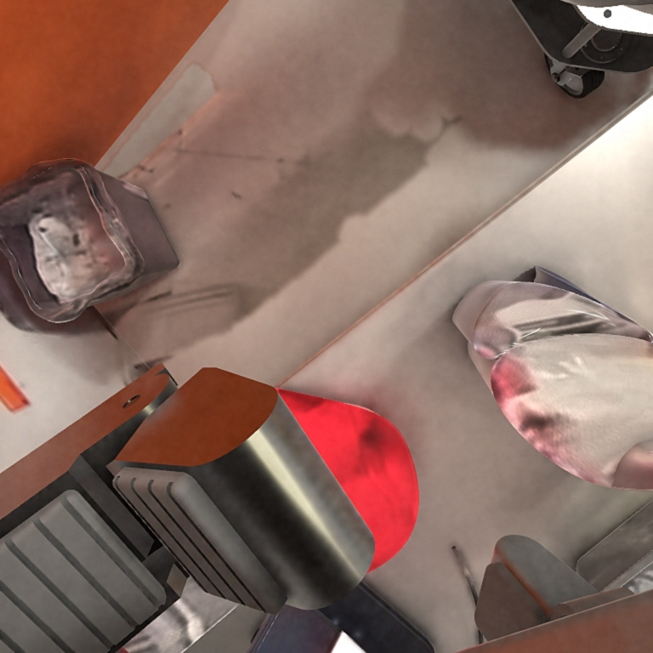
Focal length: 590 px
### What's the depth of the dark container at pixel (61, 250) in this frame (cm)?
Close to 116.4 cm.

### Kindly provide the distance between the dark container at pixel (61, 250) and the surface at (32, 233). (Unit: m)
I'd say 0.059 m.

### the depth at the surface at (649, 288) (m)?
Approximately 0.580 m.

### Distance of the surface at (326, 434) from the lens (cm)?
It's about 56.1 cm away.

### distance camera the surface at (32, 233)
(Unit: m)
The depth is 1.139 m.

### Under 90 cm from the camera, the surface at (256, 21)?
no

